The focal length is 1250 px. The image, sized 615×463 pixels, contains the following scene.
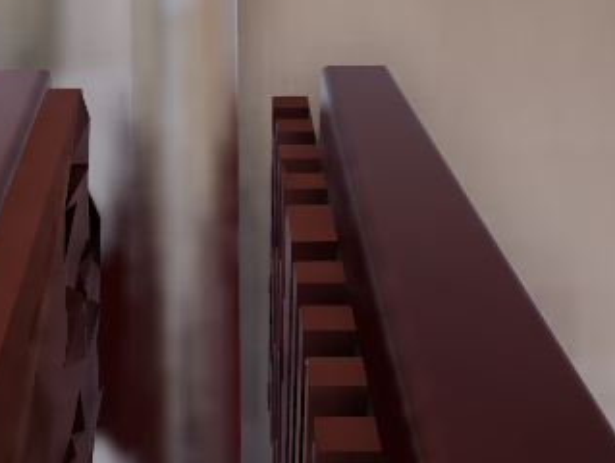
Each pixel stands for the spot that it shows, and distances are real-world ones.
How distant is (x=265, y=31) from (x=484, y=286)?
0.063 meters

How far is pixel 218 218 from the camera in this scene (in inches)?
2.60

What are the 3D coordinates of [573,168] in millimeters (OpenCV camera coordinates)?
(22, -5, 109)

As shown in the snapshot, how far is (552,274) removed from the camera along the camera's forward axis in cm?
10.8

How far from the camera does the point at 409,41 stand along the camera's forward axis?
10.8 cm

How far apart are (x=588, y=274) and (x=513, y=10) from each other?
23 mm

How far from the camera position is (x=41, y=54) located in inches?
3.59

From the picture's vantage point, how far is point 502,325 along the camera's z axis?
4.5 cm

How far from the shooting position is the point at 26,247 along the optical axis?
2.03 inches

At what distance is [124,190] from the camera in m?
0.070

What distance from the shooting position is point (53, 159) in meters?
0.061

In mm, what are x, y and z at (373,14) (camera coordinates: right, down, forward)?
(5, -18, 108)

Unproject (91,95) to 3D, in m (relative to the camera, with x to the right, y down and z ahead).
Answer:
(-0.014, -0.009, 0.079)

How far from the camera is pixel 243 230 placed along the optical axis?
0.106m
